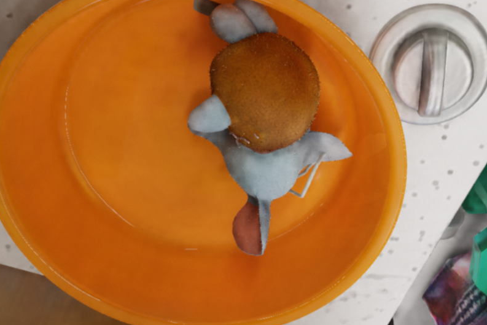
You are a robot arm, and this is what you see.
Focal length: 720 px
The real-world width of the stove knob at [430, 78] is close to 1.4 in.
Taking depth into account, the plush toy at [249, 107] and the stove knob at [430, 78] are 3.3 in apart.
